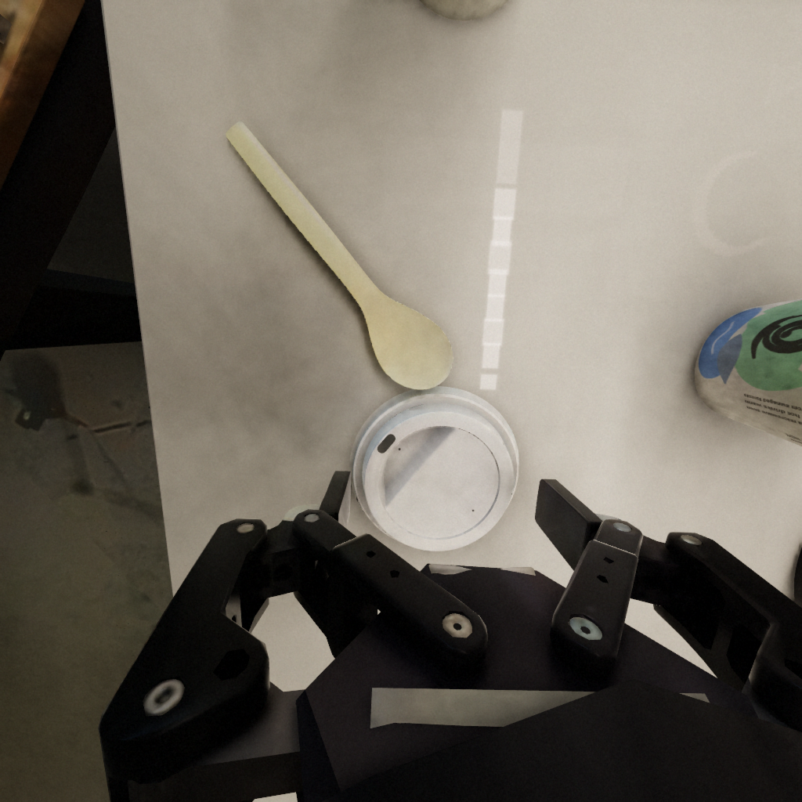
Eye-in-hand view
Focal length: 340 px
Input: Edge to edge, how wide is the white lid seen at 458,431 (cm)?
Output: 8.5
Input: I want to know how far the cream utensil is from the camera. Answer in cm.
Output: 17.2
